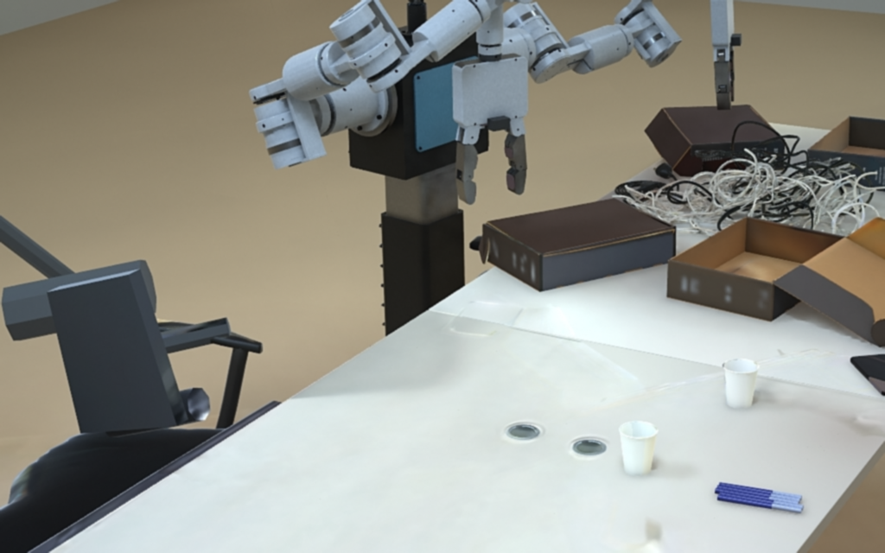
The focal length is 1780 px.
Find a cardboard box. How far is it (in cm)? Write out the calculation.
Location: (619, 230)
Edges: (482, 262), (675, 226)
Apparent size = √((675 - 482)² + (262 - 226)²) = 196 px
True size ≈ 41.7 cm
Depth = focal length × true size / apparent size = 1780 × 41.7 / 196 = 378.7 cm
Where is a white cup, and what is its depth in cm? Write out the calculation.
Location: (736, 390)
Edges: (741, 358), (741, 408)
Apparent size = 408 - 358 = 50 px
True size ≈ 8.9 cm
Depth = focal length × true size / apparent size = 1780 × 8.9 / 50 = 316.8 cm
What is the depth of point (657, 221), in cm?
379.8
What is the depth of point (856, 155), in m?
4.20
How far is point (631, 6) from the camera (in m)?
4.39
